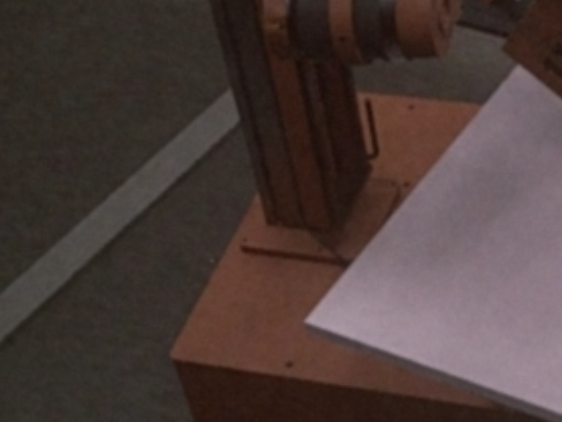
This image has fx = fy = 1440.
Which one is less deep in the scene, the spot at (414, 100) or the spot at (293, 157)? -> spot at (293, 157)
Which one is less deep in the scene, the spot at (544, 416) or the spot at (404, 161)? -> spot at (544, 416)
depth of the spot at (246, 25)
(Unit: m) Leave out the unit. -> 1.81
